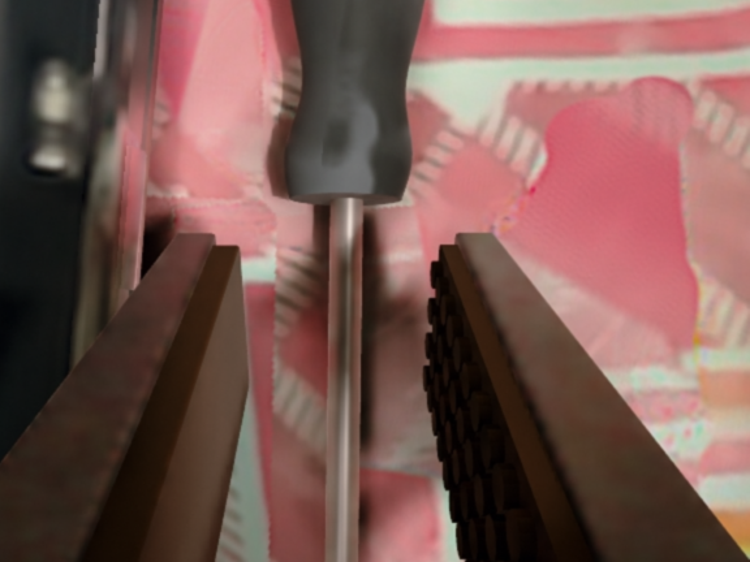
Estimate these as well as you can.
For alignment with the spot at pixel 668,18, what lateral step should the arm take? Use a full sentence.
I need to move sideways to line up with the spot at pixel 668,18, and the move is 5.8 cm to the right.
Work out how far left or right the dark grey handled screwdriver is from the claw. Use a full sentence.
Relative to the jaws, the side-to-side position of the dark grey handled screwdriver is 0.6 cm to the right.
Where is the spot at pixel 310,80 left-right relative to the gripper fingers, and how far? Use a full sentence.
The sideways correction needed to align the end effector with the spot at pixel 310,80 is 0.4 cm to the left.
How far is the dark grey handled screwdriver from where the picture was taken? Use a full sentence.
Relative to the camera, the dark grey handled screwdriver sits at a depth of 9.3 cm.
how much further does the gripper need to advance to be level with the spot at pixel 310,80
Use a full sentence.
In the gripper's forward direction, the gap from the tips to the spot at pixel 310,80 measures 3.4 cm.
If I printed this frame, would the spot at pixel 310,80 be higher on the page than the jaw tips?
Yes.
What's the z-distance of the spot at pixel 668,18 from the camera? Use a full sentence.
The depth at the spot at pixel 668,18 is 11.1 cm.
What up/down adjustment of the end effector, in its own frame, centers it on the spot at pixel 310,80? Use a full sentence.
The up/down move of the end effector in its own frame that lines it up with the spot at pixel 310,80 is 2.3 cm up.
